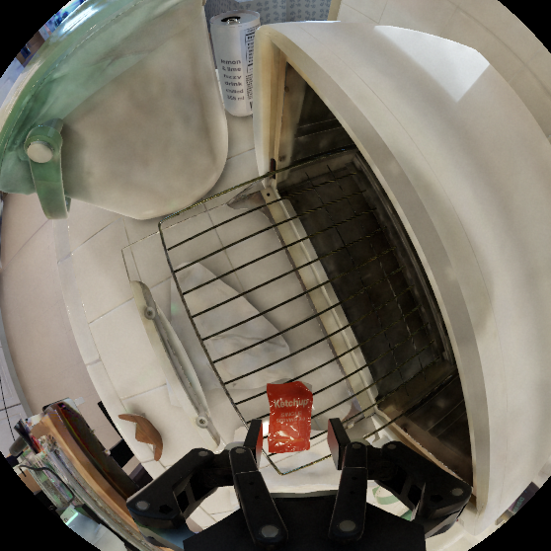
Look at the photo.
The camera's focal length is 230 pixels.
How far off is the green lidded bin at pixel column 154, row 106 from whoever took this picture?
4.3 in.
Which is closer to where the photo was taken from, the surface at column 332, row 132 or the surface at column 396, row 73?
The surface at column 396, row 73.
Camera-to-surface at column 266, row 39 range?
2.8 in.
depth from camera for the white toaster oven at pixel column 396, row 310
9.2 in.
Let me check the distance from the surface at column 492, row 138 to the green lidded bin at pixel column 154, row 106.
7.6 in.
